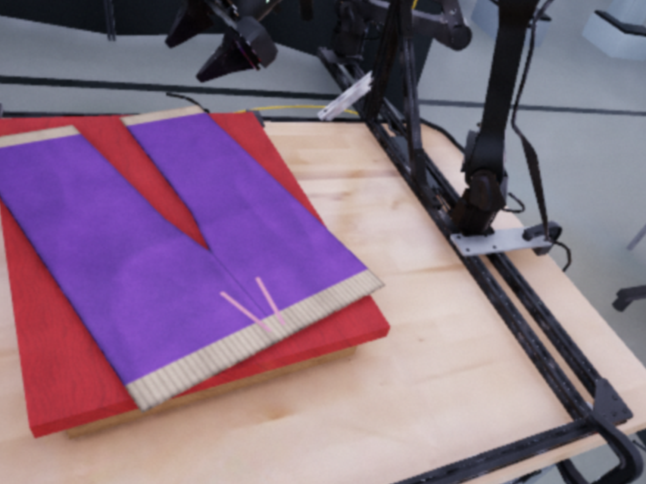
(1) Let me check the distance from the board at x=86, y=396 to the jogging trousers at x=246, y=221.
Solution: 28.6 centimeters.
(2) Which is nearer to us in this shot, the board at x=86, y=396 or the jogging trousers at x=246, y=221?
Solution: The board.
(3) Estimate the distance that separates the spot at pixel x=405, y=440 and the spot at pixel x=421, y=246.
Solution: 35.3 centimeters.
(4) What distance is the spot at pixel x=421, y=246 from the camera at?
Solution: 81.3 centimeters.
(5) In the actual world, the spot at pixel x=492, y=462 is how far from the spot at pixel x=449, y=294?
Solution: 27.5 centimeters.
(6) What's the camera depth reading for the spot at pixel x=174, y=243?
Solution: 60.1 centimeters.
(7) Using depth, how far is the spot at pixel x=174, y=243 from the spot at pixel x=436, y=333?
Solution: 36.1 centimeters.
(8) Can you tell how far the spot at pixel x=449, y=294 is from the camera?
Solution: 73.9 centimeters.
